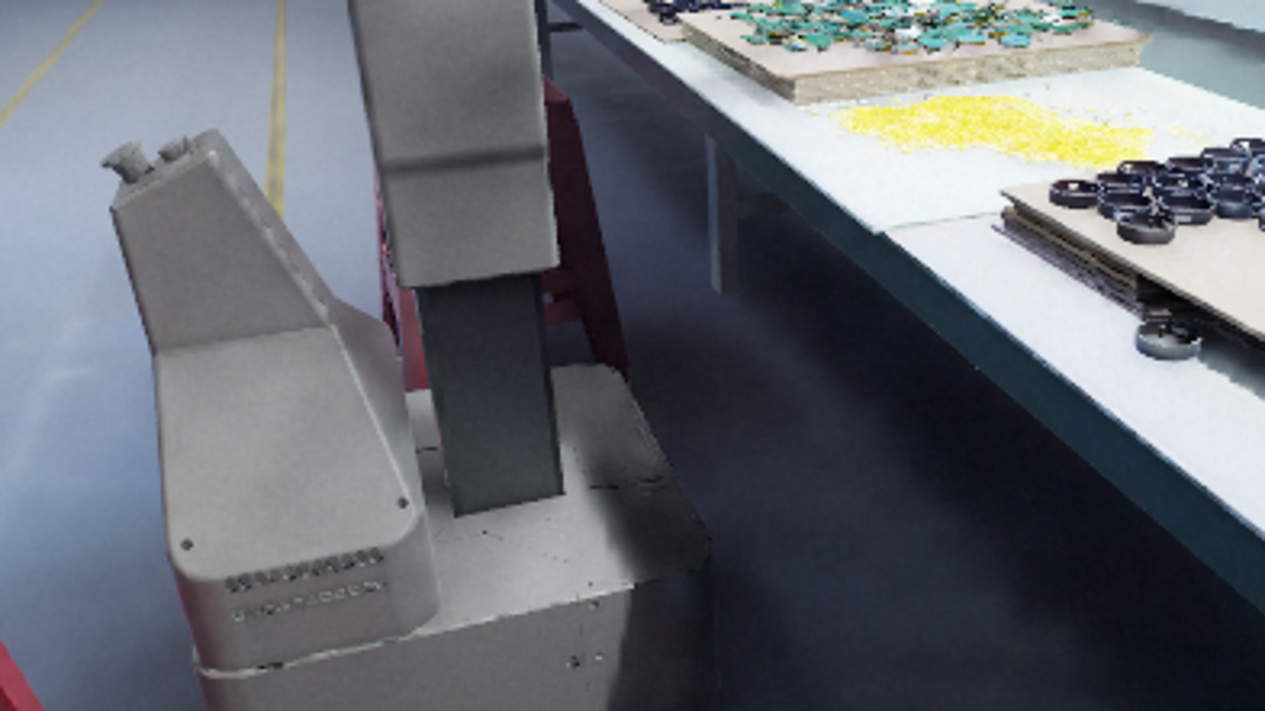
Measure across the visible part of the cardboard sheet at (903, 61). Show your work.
Physical span ≈ 38.0 cm
Opposite edges: (711, 56), (1129, 67)
Span in pixels = √((1129 - 711)² + (67 - 56)²) = 418 px
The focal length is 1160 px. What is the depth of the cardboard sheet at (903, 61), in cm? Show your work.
Distance = focal length × physical span / span in pixels = 1160 × 38.0 / 418 = 105.5 cm
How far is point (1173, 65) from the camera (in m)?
1.106
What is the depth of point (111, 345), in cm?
221.5
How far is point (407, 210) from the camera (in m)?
1.077
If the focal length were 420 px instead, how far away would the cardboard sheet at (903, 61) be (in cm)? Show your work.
Distance = focal length × physical span / span in pixels = 420 × 38.0 / 418 = 38.2 cm
